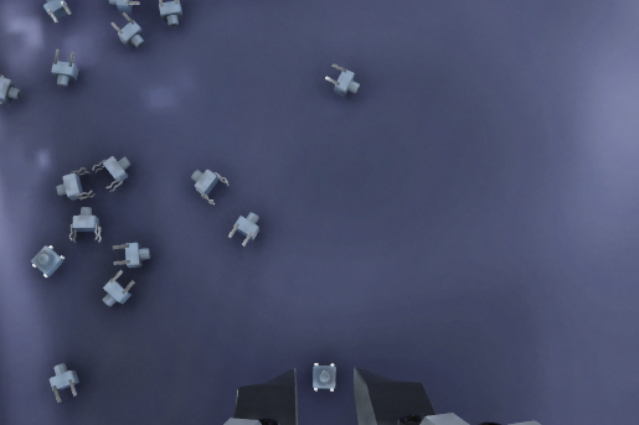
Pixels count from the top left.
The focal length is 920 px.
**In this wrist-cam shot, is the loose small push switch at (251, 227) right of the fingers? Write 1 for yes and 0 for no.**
0

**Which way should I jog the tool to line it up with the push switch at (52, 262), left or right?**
left

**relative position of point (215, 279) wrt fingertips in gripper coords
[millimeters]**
30 to the left, 18 up and 36 forward

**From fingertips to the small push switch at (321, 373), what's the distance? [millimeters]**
22

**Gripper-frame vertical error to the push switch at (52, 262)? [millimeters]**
24 up

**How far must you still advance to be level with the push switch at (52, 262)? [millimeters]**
34

